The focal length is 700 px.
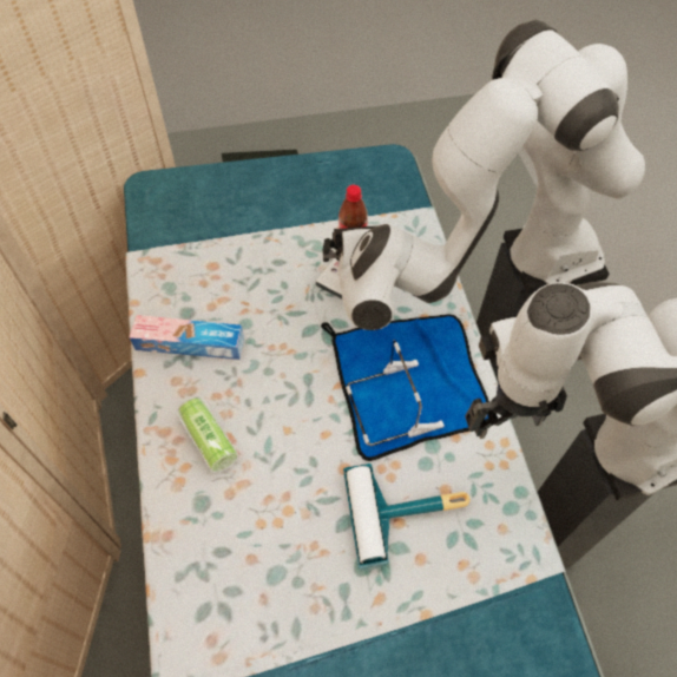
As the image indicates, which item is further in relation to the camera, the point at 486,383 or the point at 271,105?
the point at 271,105

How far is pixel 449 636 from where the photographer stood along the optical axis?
120.0 centimetres

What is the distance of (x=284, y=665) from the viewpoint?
3.885 feet

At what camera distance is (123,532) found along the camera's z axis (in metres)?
2.024

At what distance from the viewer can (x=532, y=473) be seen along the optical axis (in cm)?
209.9

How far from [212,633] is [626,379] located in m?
0.815

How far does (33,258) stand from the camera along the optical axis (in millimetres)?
1685

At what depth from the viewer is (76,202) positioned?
167.9 cm

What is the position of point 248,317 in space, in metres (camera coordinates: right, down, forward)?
(-0.186, -0.046, 1.530)

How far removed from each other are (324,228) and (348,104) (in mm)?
1473

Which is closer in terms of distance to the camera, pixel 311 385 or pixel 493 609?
pixel 493 609

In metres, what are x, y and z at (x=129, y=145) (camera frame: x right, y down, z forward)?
(-0.478, -0.451, 1.697)

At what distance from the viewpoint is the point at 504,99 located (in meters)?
0.962

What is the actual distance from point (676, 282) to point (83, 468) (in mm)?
2050

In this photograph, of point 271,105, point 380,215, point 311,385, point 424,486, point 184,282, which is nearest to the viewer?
point 424,486

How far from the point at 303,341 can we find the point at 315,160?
0.531 meters

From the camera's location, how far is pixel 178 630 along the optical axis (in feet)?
3.983
